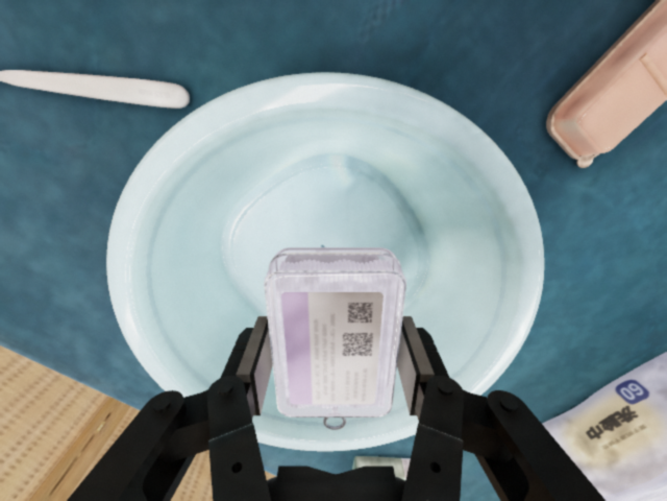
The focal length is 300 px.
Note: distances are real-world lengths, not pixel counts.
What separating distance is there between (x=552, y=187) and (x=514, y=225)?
110 mm

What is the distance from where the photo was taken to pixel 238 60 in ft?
0.644

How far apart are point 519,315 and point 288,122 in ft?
0.578

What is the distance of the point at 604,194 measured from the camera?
0.773ft

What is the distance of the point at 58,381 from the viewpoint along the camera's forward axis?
68.5cm

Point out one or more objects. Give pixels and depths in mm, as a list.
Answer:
- pink toothbrush case [631,71]: 181 mm

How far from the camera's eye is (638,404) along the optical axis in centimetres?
29.1

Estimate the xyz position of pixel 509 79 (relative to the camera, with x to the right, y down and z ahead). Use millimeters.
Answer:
(119, -116, 202)

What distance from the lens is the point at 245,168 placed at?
0.192 meters

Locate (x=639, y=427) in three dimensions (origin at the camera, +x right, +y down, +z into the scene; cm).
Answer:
(29.0, 16.7, 28.2)

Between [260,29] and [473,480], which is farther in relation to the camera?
[473,480]

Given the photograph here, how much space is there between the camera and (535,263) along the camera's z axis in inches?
6.67

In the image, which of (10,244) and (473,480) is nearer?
(10,244)

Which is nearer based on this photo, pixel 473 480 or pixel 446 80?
pixel 446 80

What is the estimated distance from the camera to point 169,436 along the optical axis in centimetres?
9.0

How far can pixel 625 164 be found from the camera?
0.226m

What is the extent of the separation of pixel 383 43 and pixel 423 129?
94mm

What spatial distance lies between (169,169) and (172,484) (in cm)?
12.8
